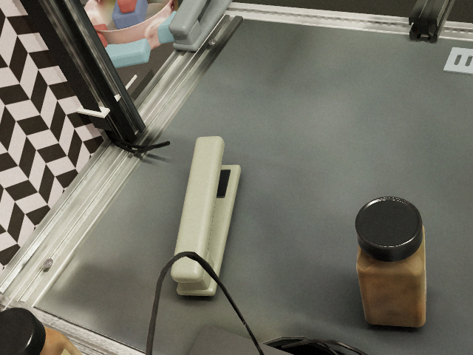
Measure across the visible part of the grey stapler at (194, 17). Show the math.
Actual size ~ 4.9 cm
Endpoints: (179, 7), (211, 30)
Size in the image = sqrt((211 - 179)**2 + (30 - 7)**2) = 39 px
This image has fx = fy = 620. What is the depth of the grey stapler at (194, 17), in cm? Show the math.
Depth = focal length * actual size / size in the image = 620 * 4.9 / 39 = 77.9 cm
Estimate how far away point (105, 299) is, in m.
0.555
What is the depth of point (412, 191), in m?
0.552
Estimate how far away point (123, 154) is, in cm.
66.9
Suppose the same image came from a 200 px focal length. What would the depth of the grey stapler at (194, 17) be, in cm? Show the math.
Depth = focal length * actual size / size in the image = 200 * 4.9 / 39 = 25.1 cm
